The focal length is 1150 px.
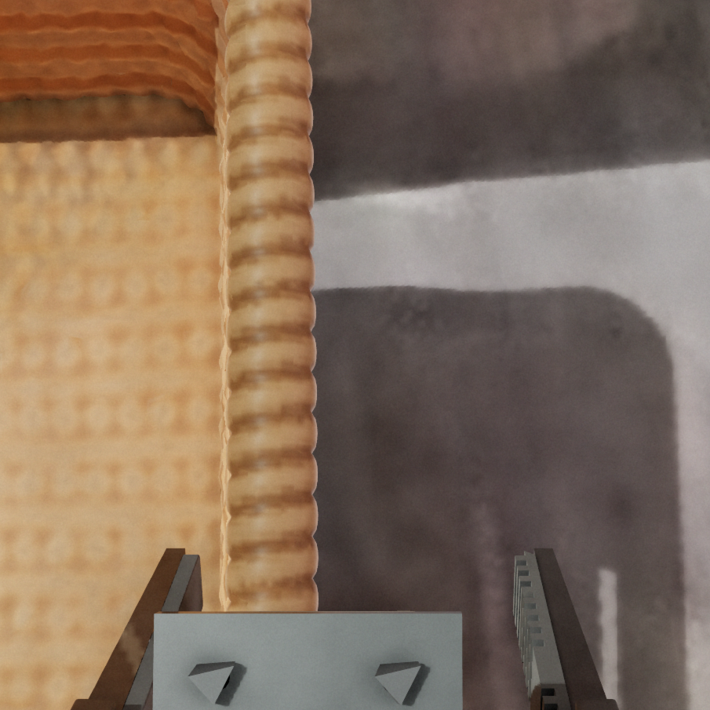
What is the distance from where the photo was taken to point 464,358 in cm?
41.6

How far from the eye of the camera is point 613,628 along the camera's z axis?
391mm

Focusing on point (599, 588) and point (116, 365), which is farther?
point (599, 588)

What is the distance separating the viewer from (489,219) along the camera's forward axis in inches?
16.85

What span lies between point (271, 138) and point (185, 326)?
0.097 meters

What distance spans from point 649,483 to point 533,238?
0.325 feet

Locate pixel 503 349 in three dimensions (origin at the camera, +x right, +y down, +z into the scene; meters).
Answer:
(0.054, -0.002, 0.416)

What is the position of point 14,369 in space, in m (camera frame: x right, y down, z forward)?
(-0.081, 0.003, 0.279)

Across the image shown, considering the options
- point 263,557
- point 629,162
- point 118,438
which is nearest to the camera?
point 263,557

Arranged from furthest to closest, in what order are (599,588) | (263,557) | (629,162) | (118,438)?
(629,162)
(599,588)
(118,438)
(263,557)

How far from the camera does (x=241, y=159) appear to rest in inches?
7.56

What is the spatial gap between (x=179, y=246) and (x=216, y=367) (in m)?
0.032

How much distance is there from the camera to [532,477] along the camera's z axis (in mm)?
405

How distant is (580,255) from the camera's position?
0.424 meters

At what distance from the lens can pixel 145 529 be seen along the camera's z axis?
0.882 feet

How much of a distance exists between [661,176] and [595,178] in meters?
0.025

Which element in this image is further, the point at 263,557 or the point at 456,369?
the point at 456,369

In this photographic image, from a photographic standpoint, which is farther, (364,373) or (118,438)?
(364,373)

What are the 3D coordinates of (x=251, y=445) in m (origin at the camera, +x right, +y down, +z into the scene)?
(-0.016, 0.014, 0.182)

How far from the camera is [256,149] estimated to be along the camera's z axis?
7.52 inches

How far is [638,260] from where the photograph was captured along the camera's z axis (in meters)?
0.423

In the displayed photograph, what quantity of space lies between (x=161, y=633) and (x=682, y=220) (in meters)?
0.361
